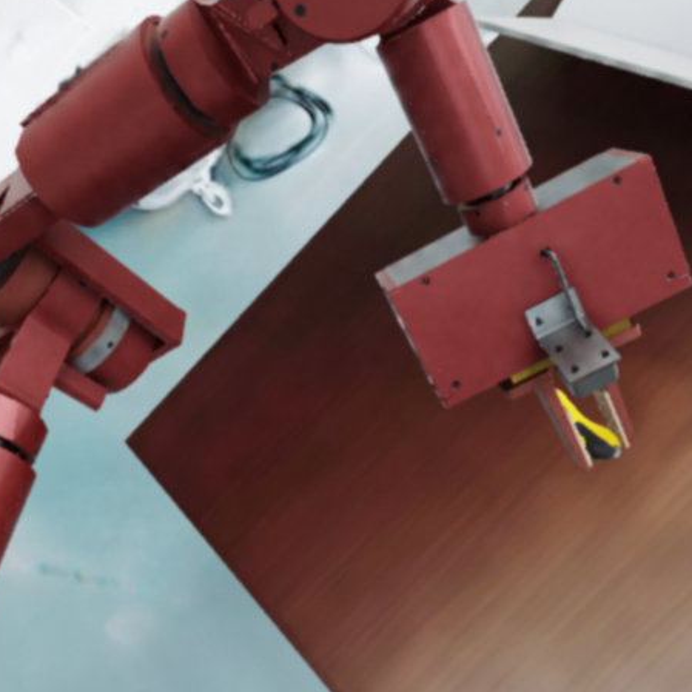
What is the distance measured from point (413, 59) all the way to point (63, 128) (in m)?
0.17

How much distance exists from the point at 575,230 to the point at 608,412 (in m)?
0.12

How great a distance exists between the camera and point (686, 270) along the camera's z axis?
0.41 m

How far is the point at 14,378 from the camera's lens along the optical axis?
434mm

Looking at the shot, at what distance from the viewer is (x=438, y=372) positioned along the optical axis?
40.8 cm

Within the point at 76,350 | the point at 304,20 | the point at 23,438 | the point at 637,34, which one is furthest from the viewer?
the point at 637,34

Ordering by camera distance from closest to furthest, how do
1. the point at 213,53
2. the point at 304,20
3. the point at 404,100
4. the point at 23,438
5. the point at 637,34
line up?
the point at 304,20 < the point at 213,53 < the point at 404,100 < the point at 23,438 < the point at 637,34

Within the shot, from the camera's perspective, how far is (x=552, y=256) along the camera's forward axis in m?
0.38

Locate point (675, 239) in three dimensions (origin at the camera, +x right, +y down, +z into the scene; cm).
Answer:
(16.5, -5.3, 40.1)

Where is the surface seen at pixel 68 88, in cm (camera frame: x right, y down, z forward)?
(-13.4, -12.4, 37.1)

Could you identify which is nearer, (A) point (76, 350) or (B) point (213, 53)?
(B) point (213, 53)

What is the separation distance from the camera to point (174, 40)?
341mm

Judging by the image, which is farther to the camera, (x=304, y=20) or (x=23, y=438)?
(x=23, y=438)

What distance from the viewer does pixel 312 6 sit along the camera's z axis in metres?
0.29

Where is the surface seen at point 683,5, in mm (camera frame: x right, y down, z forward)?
(304, -307, 730)

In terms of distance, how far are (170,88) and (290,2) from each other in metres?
0.09

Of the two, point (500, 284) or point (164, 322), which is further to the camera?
point (164, 322)

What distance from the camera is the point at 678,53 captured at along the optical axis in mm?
717

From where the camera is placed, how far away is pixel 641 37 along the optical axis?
73.2cm

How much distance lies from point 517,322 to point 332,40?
0.577ft

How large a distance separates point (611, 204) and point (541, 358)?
0.08 metres

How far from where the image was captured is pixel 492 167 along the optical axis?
0.38m

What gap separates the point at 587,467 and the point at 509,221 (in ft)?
0.51
